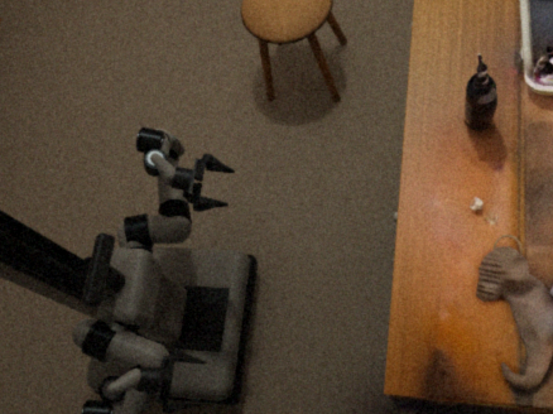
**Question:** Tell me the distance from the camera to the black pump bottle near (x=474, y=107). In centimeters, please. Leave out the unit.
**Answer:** 143

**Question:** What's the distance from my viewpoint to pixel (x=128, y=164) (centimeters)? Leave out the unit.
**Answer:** 266

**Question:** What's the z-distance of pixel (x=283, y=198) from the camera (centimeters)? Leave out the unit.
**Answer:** 246

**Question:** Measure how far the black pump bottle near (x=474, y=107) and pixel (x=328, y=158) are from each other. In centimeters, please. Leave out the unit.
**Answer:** 107

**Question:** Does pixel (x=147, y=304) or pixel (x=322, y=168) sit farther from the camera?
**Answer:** pixel (x=322, y=168)

